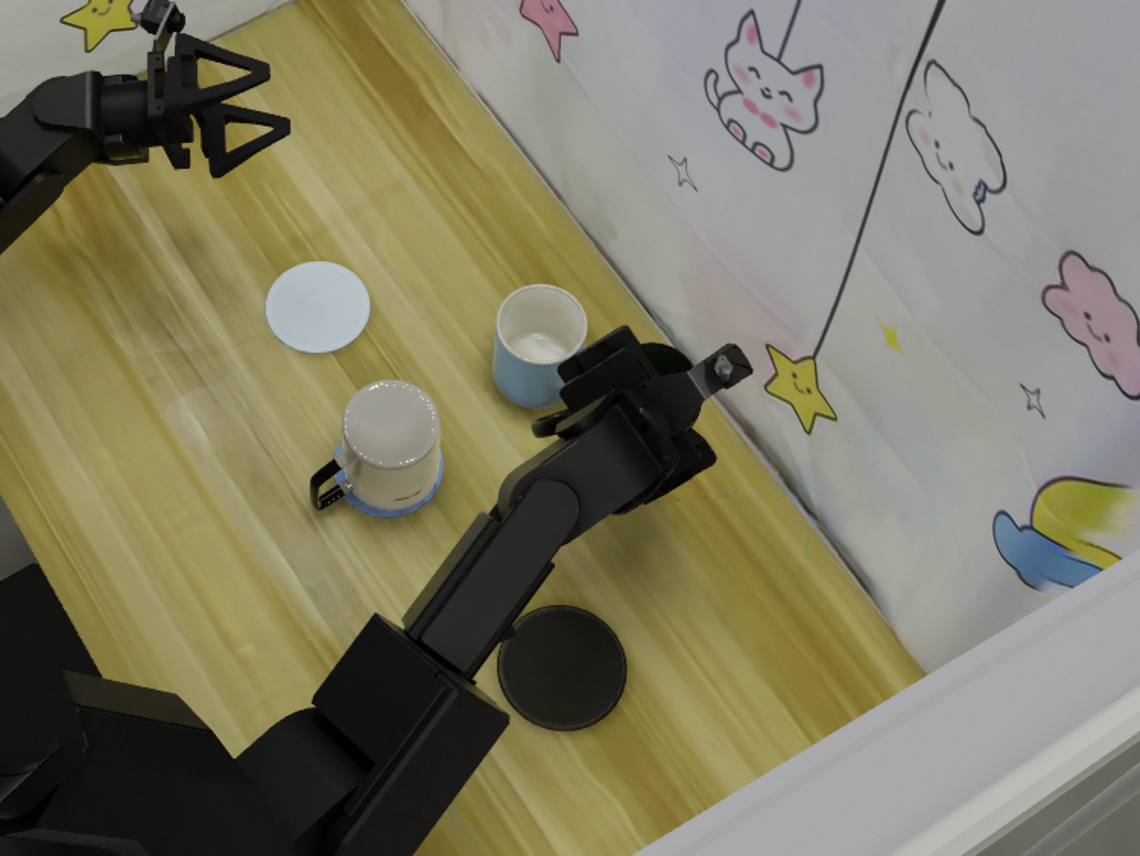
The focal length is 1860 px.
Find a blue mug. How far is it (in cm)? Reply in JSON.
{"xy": [534, 379], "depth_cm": 164.9}
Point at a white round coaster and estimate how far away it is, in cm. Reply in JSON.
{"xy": [338, 295], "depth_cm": 175.7}
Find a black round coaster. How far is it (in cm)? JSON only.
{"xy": [555, 660], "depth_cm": 158.6}
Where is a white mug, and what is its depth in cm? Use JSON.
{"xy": [388, 437], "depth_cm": 158.6}
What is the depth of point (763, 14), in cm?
135.3
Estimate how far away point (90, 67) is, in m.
1.840
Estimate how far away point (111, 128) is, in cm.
154.9
